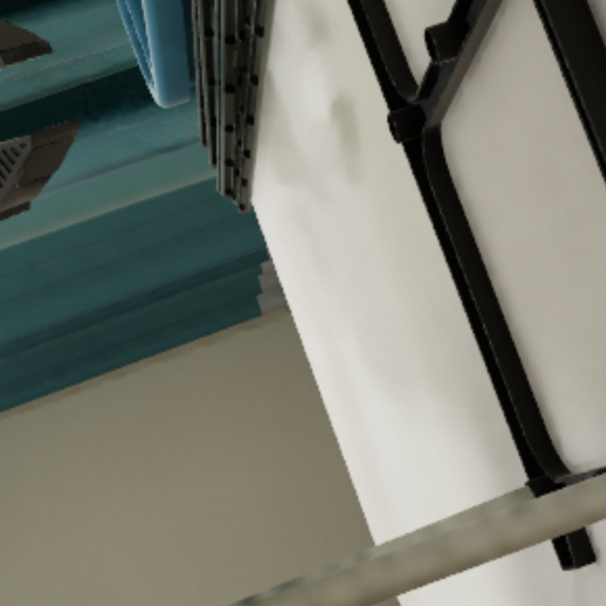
The camera sees point (180, 119) at a depth of 186 centimetres.
The camera sees point (48, 136) at a depth of 57 centimetres.
The distance between the lens and point (575, 296) is 40 centimetres.
The nearer to the camera, of point (507, 57) and point (334, 398), is point (507, 57).
Of point (255, 69) and point (517, 467), the more remote from the camera is point (255, 69).
The vector from point (507, 57) to point (517, 467) has a length of 20 centimetres.
